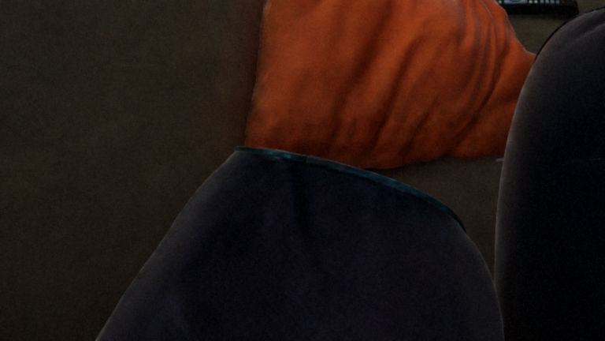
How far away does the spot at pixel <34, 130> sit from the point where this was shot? 5.2 in
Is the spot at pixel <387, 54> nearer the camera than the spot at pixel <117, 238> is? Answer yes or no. No
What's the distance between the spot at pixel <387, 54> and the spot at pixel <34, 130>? 11.4 in
